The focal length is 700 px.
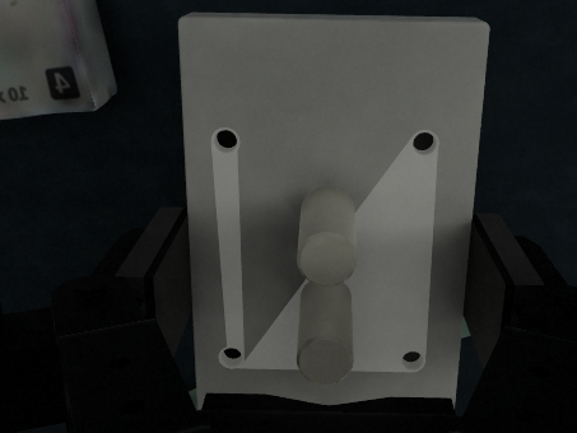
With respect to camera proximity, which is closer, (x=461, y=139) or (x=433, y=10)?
(x=461, y=139)

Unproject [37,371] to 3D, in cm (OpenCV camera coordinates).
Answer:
(-3.7, 2.3, 10.7)

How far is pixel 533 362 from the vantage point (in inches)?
3.27

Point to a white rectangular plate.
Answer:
[378,218]

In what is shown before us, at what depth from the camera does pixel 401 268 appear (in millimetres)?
148

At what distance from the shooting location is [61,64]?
0.662 feet

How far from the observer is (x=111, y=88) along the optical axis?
0.22 meters

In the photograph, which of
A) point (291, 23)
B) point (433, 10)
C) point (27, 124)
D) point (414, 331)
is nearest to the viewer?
point (291, 23)

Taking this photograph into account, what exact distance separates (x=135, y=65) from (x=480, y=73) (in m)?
0.13

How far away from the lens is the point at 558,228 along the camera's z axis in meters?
0.23

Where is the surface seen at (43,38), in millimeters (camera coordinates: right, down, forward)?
(-69, -50, 200)

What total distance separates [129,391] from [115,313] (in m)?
0.03

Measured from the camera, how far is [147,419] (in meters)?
0.07

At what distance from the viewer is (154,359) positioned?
84mm

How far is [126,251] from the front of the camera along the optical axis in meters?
0.14

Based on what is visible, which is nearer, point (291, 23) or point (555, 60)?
point (291, 23)

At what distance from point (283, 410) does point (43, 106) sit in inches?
5.95

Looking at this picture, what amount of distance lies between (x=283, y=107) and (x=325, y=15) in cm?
2.0
